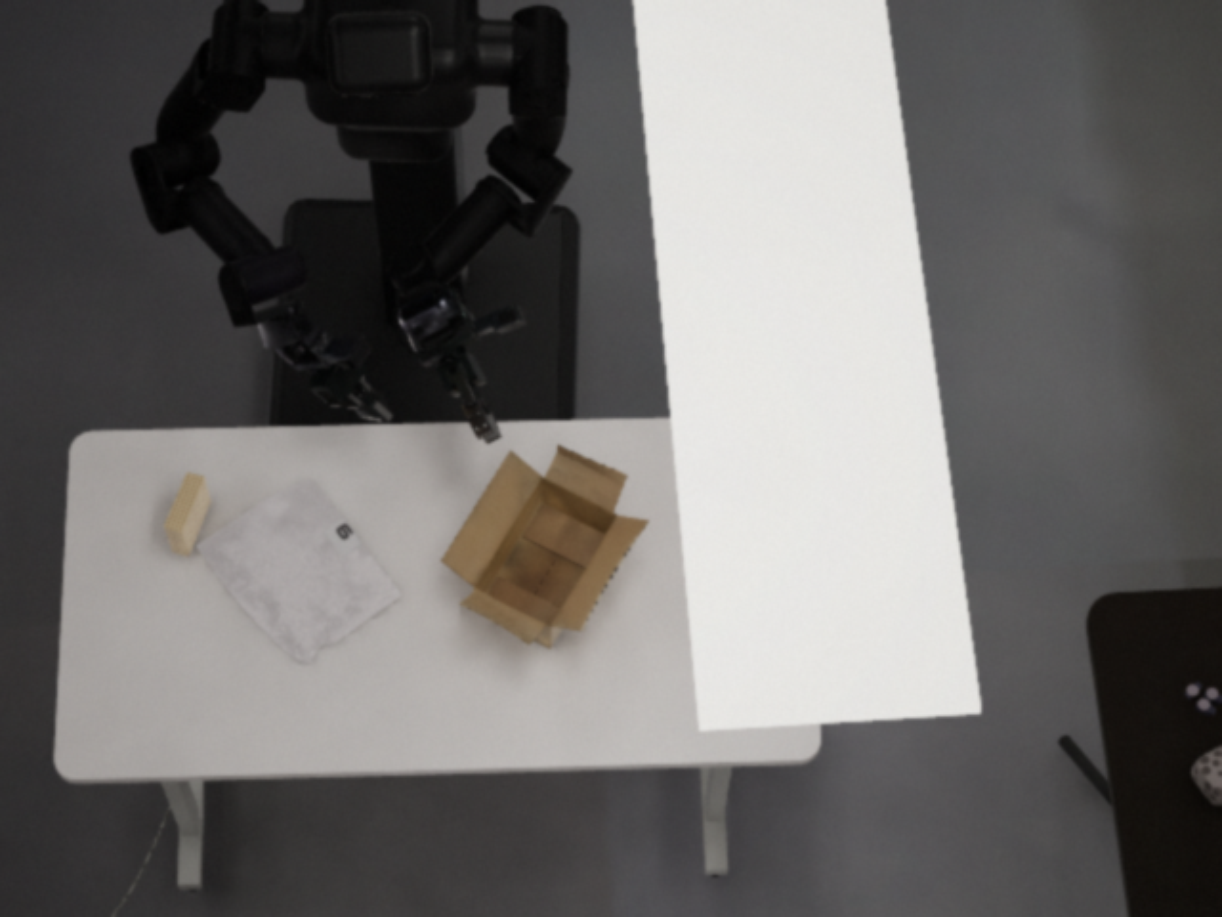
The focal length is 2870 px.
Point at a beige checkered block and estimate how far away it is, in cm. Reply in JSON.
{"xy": [186, 530], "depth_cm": 451.7}
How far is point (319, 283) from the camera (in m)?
5.455
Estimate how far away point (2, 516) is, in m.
5.483
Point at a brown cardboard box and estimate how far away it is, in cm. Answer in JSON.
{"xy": [524, 570], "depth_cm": 458.6}
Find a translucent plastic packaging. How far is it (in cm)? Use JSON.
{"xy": [293, 591], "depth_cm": 456.2}
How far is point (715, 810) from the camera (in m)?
5.100
